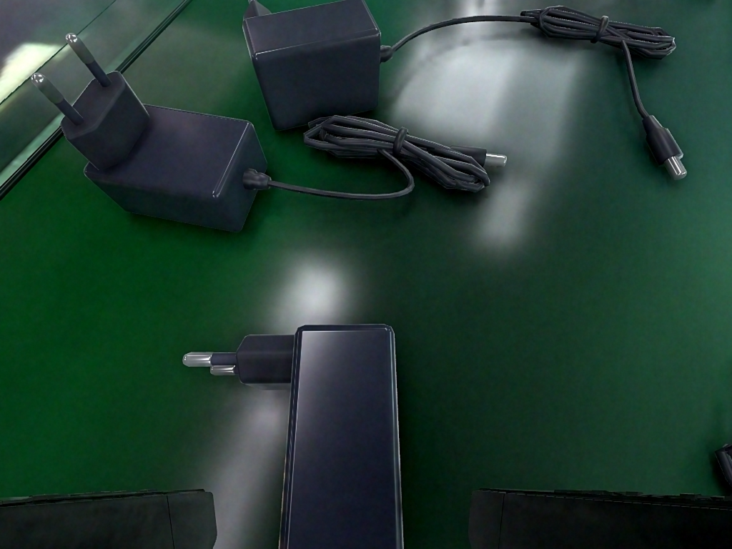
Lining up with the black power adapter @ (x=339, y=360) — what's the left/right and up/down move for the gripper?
1 mm left and 18 mm up
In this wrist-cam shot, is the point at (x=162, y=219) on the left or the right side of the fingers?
left
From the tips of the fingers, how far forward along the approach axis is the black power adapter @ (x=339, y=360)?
20 mm
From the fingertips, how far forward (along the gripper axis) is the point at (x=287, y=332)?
62 mm
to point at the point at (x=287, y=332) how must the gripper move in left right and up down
24 mm left and 9 mm up
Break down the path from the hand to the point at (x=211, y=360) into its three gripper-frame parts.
38 mm left, 14 mm up and 27 mm forward
